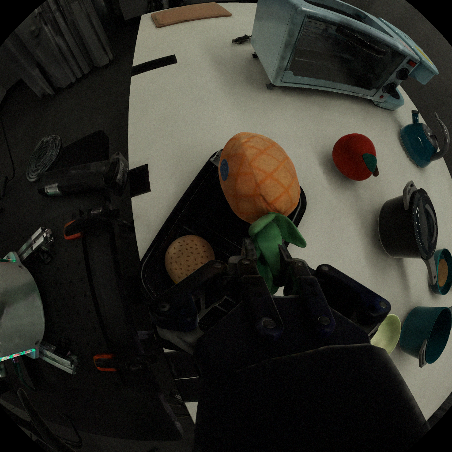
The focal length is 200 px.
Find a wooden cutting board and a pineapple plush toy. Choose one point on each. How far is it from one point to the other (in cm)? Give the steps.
Wooden cutting board: at (193, 14), depth ≈ 40.7 cm
Pineapple plush toy: at (253, 186), depth ≈ 16.0 cm
Gap in the image plane ≈ 72.4 cm
Depth gap = 40.7 − 16.0 = 24.7 cm
Total distance = √(gap in the image plane² + depth gap²) = √(72.4² + 24.7²) = 76.5 cm
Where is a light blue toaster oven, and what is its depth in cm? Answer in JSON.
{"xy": [350, 57], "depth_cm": 21.3}
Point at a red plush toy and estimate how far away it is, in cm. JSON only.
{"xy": [349, 153], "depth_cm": 24.9}
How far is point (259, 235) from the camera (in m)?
0.160
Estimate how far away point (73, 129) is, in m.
1.164
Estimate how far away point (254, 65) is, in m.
0.354
